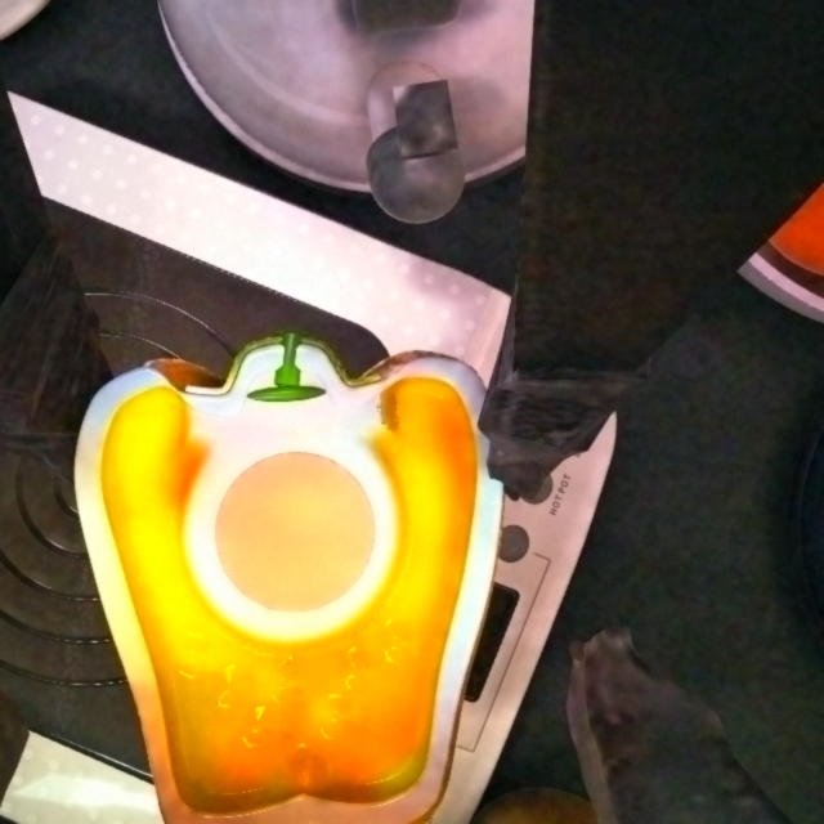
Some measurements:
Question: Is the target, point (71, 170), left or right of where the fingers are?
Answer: Left.

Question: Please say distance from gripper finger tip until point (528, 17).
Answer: 6.0 inches.

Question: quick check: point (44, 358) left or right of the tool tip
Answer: Left.

